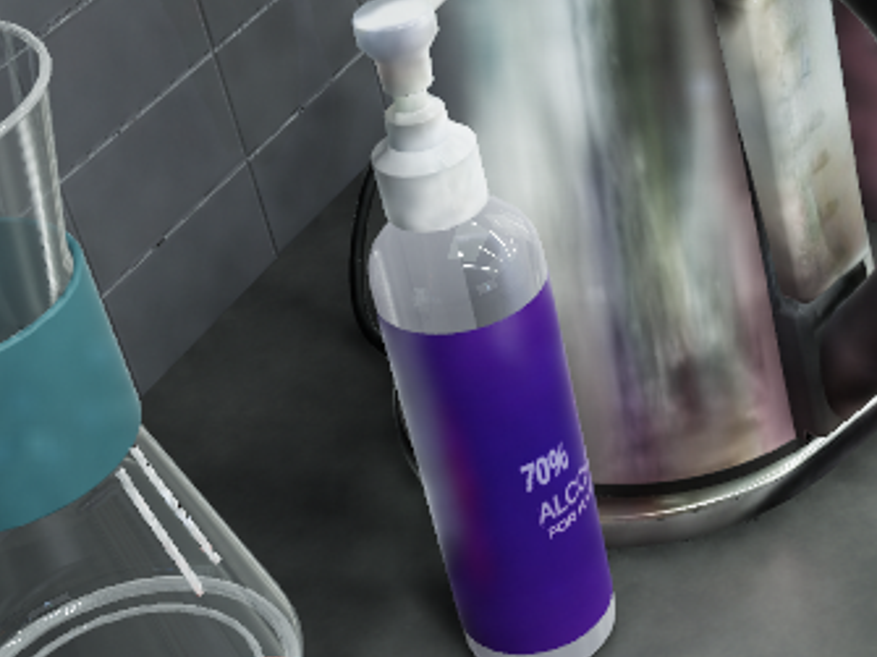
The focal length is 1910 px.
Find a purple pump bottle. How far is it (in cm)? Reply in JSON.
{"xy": [503, 362], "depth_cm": 50.1}
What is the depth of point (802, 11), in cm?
53.8
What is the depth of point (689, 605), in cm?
58.9
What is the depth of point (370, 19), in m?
0.458
